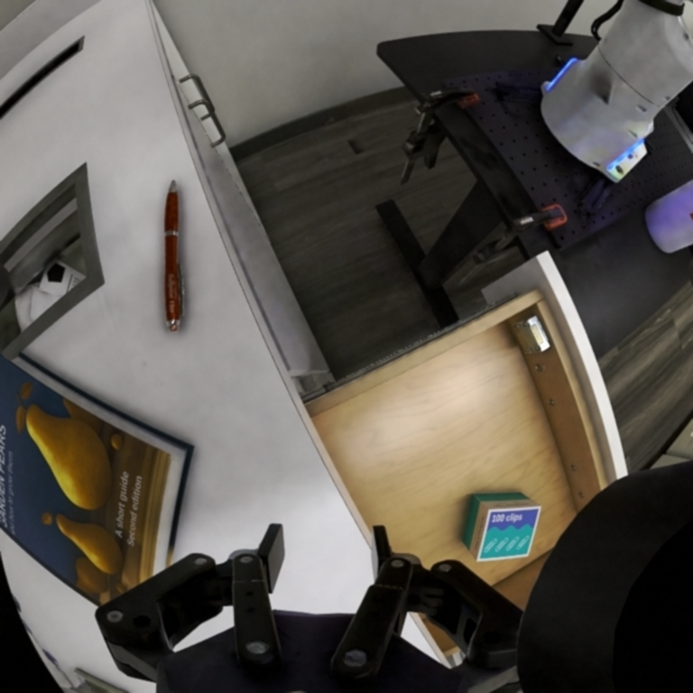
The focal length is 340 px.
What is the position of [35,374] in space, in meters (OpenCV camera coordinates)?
(-0.299, 0.027, 0.228)

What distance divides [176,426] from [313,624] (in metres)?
0.201

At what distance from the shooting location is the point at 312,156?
3.828 feet

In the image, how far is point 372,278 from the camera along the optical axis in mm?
1131

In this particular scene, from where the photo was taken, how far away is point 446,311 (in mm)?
1060

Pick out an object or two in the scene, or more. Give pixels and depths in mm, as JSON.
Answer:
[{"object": "red pen", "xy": [170, 289], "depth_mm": 232}]

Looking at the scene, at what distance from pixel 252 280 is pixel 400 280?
0.886 metres

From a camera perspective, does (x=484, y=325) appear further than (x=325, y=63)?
No

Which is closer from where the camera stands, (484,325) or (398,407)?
(484,325)

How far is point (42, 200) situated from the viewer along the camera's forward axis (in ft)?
0.829

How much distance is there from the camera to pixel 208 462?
0.235 m

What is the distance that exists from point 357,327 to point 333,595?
0.933 metres

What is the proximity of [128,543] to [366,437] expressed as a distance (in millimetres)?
280

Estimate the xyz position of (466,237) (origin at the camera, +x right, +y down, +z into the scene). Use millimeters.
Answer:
(249, -225, 645)

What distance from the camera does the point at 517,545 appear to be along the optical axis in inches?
12.74

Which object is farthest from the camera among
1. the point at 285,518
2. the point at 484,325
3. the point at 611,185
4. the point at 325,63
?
the point at 325,63

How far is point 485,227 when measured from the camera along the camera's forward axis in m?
0.562

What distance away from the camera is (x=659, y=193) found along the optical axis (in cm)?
37.1
